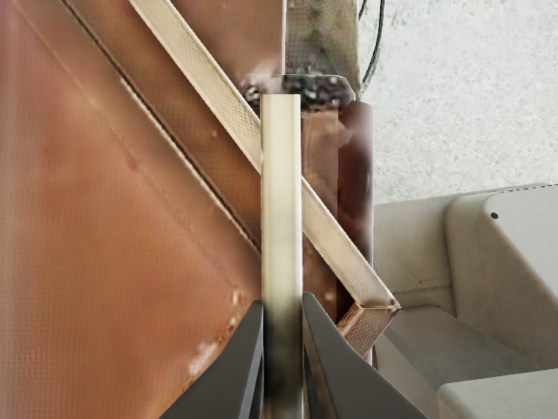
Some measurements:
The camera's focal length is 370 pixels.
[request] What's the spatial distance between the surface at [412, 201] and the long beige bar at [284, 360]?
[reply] ~588 millimetres
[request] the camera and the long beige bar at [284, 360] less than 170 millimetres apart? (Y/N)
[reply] Y
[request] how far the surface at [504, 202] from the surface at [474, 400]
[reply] ~335 millimetres
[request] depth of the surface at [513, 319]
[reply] ~501 millimetres
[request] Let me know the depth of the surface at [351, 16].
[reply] ~151 millimetres
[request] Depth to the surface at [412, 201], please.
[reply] ~642 millimetres
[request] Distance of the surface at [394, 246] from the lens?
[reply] ~640 millimetres
